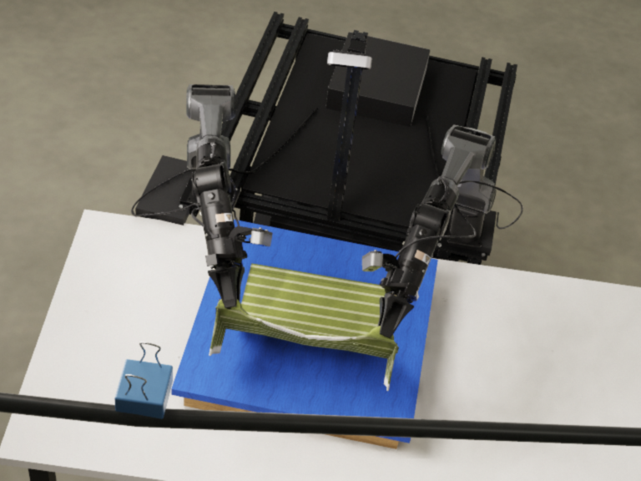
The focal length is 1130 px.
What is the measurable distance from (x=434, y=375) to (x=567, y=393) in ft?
0.941

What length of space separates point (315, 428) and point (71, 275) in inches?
56.32

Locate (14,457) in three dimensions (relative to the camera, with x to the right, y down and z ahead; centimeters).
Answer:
(-58.4, 41.3, 217.6)

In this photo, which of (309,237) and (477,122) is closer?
(309,237)

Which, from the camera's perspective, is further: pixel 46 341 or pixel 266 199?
pixel 266 199

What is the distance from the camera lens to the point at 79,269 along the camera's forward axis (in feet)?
8.252

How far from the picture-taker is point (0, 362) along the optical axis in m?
3.238

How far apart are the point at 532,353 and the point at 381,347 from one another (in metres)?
0.513

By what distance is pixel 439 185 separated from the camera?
2135 mm

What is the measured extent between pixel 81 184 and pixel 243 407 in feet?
5.709

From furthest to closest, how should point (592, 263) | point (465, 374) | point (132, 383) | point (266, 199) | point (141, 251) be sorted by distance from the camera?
point (592, 263)
point (266, 199)
point (141, 251)
point (465, 374)
point (132, 383)

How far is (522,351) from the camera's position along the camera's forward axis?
8.097 ft

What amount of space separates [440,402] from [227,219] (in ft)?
2.066

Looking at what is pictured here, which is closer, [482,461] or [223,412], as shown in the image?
[223,412]

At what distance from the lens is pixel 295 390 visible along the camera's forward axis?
224.5 cm

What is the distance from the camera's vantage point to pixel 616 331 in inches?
99.70

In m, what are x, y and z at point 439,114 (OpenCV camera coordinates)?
(0.317, -0.334, 3.012)

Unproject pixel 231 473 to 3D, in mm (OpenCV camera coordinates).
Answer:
(-172, 449, 2194)

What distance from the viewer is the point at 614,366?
2462 millimetres

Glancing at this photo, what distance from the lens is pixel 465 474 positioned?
7.341 feet

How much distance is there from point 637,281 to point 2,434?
2.027 metres

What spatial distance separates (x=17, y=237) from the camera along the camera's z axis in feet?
11.719

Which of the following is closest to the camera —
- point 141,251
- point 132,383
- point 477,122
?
point 132,383
